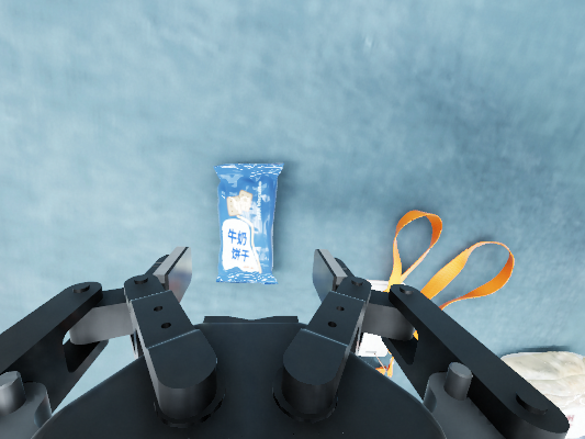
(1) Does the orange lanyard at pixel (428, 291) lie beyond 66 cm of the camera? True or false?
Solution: False.
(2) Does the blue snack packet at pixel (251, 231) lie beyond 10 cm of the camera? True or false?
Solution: True.
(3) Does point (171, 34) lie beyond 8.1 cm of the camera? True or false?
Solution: True.
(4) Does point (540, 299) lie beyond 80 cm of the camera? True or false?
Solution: False.
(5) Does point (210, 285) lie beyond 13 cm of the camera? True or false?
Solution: True.
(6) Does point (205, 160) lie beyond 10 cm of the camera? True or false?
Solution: True.
